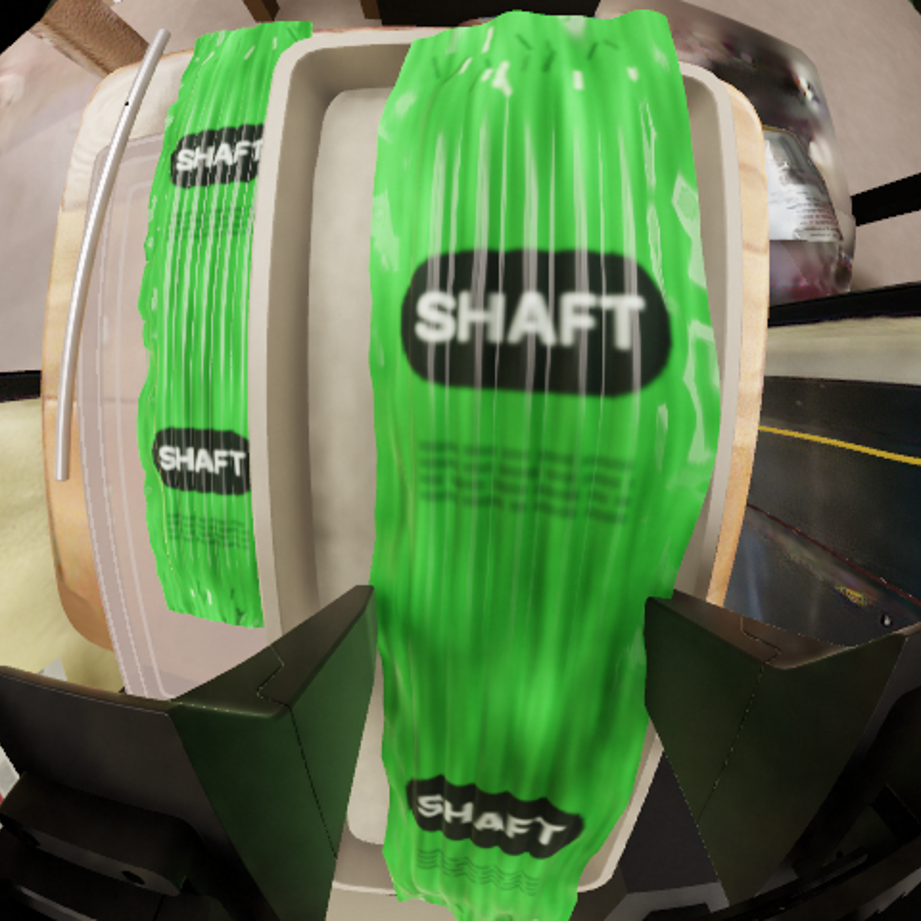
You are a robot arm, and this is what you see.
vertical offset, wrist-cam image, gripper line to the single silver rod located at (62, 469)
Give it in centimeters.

up 1.1 cm

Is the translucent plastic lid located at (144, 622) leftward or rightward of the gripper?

left

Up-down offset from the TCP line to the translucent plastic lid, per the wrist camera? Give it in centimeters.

down 6.2 cm

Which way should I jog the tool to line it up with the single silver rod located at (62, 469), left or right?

left

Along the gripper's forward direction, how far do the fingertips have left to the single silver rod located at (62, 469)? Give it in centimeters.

roughly 7.6 cm

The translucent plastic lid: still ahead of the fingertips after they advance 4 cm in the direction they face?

yes

